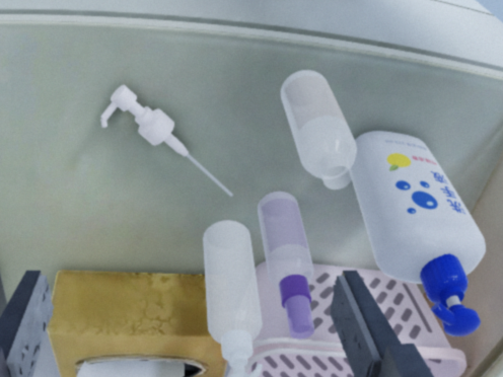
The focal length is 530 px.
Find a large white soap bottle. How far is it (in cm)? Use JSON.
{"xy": [404, 181], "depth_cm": 37.2}
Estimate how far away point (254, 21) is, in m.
0.400
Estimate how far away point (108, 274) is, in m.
0.541
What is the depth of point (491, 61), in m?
0.419
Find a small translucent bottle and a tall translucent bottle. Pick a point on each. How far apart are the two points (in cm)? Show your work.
Small translucent bottle: pixel (326, 152), depth ≈ 32.6 cm
Tall translucent bottle: pixel (238, 296), depth ≈ 42.8 cm
Offset in the image plane ≈ 11.5 cm
Depth offset = 42.8 - 32.6 = 10.2 cm
Total distance = sqrt(offset in the image plane^2 + depth offset^2) = sqrt(11.5^2 + 10.2^2) = 15.4 cm
